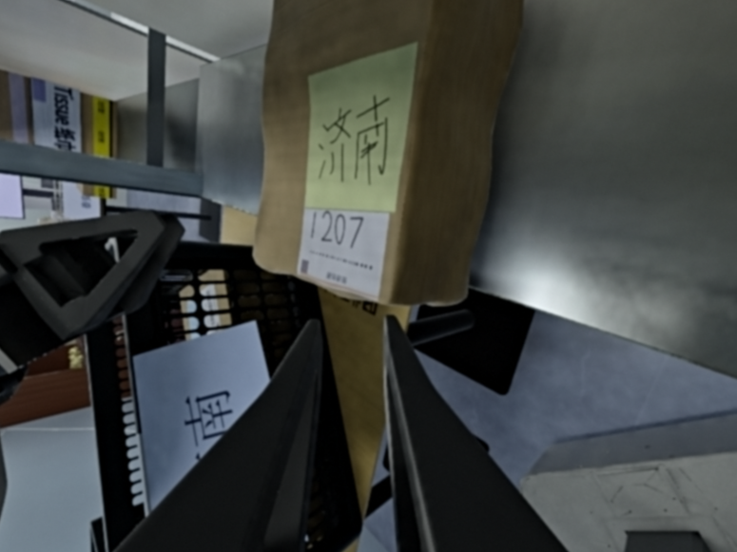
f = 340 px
**Question:** Distance of the brown parcel at (363, 214) from the lens?
[a] 37.2 cm
[b] 76.7 cm
[c] 18.1 cm
**Answer:** [c] 18.1 cm

**Question:** Distance of the point at (723, 452) from the lens?
[a] 58.2 cm
[b] 99.3 cm
**Answer:** [a] 58.2 cm

**Question:** Distance of the point at (346, 45) from the lens?
[a] 18.1 cm
[b] 9.4 cm
**Answer:** [a] 18.1 cm

**Question:** Distance of the point at (630, 523) from the lens?
[a] 139.1 cm
[b] 67.2 cm
**Answer:** [b] 67.2 cm

**Question:** Distance of the point at (294, 37) from the lens?
[a] 21.1 cm
[b] 37.5 cm
**Answer:** [a] 21.1 cm

**Question:** Distance of the point at (376, 3) from the lens?
[a] 16.6 cm
[b] 67.2 cm
[c] 33.4 cm
**Answer:** [a] 16.6 cm

**Question:** Which is closer to where the photo was taken from, the point at (727, 471) or the point at (305, 442)?
[a] the point at (305, 442)
[b] the point at (727, 471)
**Answer:** [a] the point at (305, 442)

